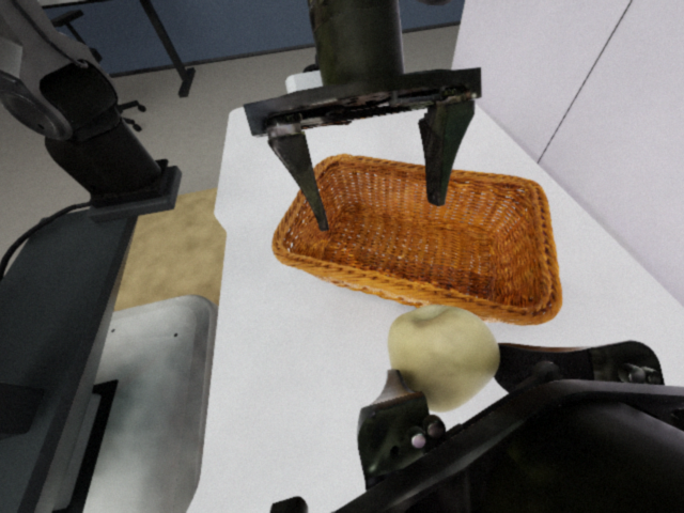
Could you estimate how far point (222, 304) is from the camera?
0.36 m

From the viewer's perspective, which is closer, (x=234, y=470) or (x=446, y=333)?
(x=446, y=333)

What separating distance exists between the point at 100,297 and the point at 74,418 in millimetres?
138

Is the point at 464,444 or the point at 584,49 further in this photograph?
the point at 584,49

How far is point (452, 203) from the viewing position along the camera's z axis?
1.131 feet

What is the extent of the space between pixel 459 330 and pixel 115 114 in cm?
48.3

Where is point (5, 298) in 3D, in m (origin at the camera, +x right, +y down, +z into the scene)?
(-0.431, 0.055, 0.369)

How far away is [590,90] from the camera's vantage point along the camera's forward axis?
0.35m

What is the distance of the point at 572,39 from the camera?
365 millimetres

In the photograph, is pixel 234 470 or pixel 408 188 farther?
pixel 408 188

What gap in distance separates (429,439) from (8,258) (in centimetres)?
62.7

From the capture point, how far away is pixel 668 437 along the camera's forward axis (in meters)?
0.05

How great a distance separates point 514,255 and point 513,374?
0.721ft

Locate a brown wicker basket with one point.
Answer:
(525, 271)

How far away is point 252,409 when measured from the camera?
0.28 m

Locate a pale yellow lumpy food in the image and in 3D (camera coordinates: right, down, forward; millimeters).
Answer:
[431,340], at (44, 41, 124)

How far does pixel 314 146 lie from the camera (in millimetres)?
561

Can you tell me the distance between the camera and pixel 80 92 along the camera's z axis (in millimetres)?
327

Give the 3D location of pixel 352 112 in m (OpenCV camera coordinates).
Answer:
(0.009, -0.101, 0.183)
